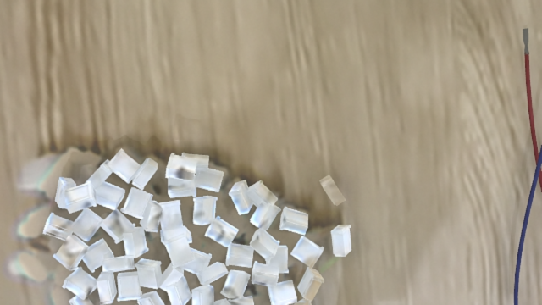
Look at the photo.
1. At what distance from the camera does the point at (213, 275) appear?
The depth is 0.19m.
2. What is the depth value of the point at (203, 252)?
0.19m from the camera.
3. What distance is the point at (307, 282) from the camera at?
0.19m.
4. What's the z-distance of the point at (150, 219) from the camera?
It's 0.18m away.
5. what's the real distance the point at (213, 275) to the point at (150, 219)
~0.03m
